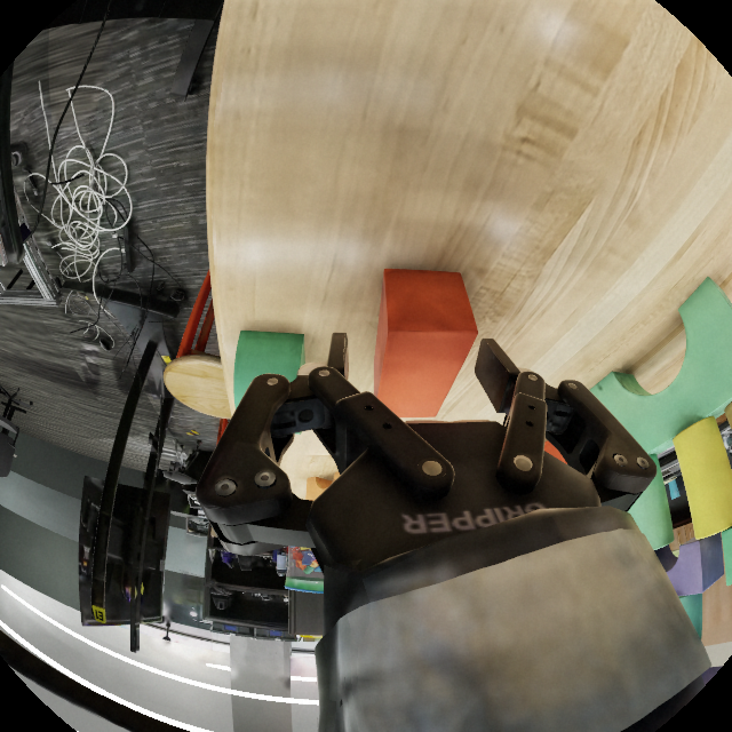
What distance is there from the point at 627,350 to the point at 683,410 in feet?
0.22

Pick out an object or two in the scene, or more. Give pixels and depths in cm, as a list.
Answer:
- red block [420,380]: 14.7 cm
- yellow cylinder block [714,474]: 10.4 cm
- stool [192,371]: 75.7 cm

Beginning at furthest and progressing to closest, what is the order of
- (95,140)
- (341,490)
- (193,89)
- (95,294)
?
(95,294)
(95,140)
(193,89)
(341,490)

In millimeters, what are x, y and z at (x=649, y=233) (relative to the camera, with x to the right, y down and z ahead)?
(145, -68, 109)

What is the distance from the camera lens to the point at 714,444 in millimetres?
111

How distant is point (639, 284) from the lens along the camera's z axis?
13.7 cm

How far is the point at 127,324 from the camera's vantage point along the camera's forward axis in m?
1.30

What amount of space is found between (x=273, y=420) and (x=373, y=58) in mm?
127

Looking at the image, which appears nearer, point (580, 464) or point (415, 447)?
point (415, 447)

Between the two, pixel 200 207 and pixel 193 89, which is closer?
pixel 193 89

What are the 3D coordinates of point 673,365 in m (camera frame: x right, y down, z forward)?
(0.296, -0.001, 0.209)

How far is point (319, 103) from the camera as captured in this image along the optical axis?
80 millimetres

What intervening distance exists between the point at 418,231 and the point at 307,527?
115 millimetres

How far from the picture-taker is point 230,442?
0.269 feet

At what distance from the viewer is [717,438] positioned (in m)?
0.11

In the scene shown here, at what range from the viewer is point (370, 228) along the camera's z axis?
0.12m

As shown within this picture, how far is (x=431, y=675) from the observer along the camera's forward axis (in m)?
0.02

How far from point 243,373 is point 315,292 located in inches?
2.34
